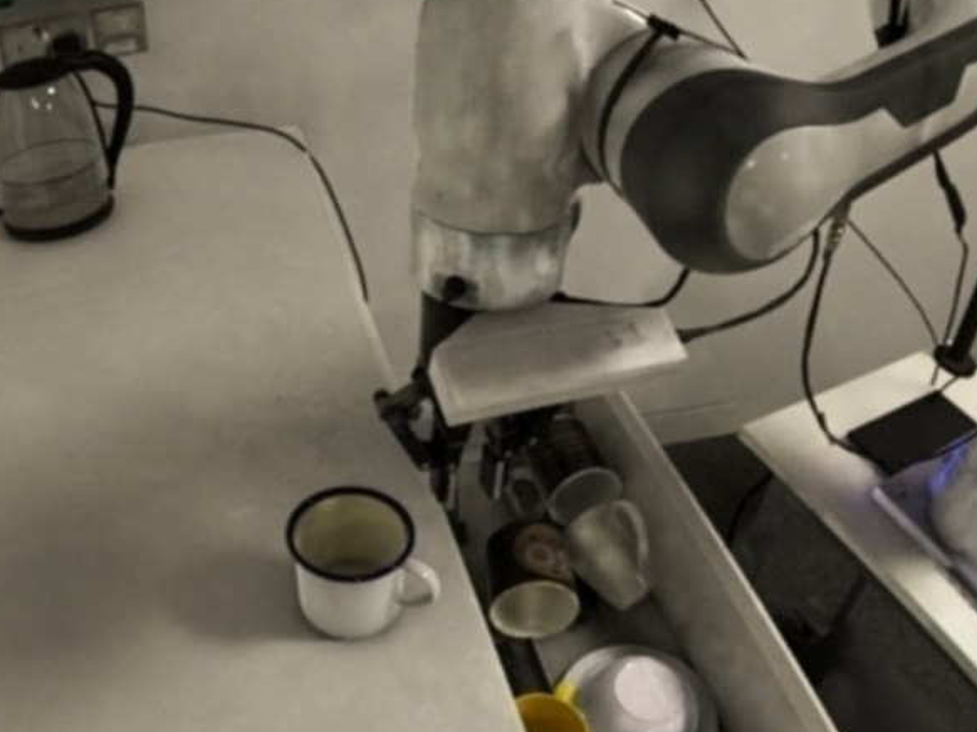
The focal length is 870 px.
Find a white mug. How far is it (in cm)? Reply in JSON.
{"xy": [348, 593], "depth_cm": 60.6}
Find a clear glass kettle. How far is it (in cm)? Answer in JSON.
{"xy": [56, 123], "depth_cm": 103.5}
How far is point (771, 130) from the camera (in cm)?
32.4
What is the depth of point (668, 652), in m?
0.86
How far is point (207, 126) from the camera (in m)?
1.38
